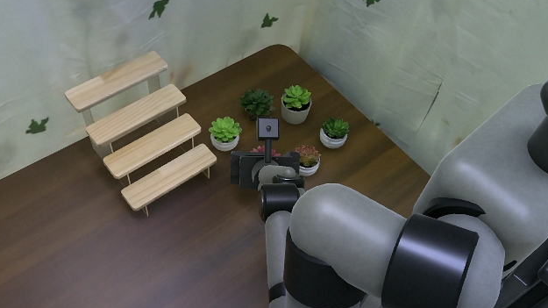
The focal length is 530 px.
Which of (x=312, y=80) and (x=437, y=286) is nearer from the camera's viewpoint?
(x=437, y=286)

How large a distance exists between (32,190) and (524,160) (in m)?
0.931

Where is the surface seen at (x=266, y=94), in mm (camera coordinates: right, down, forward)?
(-16, -138, 1220)

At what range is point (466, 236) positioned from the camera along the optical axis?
1.500ft

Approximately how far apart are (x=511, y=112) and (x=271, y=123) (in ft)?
1.682

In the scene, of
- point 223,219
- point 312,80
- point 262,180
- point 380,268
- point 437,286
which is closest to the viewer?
point 437,286

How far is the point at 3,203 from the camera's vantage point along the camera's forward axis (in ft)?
3.452

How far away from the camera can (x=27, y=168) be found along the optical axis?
1.103 metres

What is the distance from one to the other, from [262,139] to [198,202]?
0.213m

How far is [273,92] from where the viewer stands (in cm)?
129.0

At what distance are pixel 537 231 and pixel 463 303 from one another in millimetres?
95

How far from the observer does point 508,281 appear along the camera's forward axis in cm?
56.1

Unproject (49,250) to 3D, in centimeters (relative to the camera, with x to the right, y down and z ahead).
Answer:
(-42.7, 18.3, 100.3)

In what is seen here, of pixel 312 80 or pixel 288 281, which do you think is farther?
pixel 312 80

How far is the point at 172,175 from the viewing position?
1.062 metres

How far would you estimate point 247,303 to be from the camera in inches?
38.49

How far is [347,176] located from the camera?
3.818 feet

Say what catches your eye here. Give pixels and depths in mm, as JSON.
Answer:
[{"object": "light green succulent", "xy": [227, 138], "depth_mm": 1136}, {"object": "wooden tiered display shelf", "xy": [95, 89], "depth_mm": 998}, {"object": "bright green succulent", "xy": [298, 113], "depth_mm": 1197}, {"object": "dark green succulent", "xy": [251, 99], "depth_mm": 1198}]
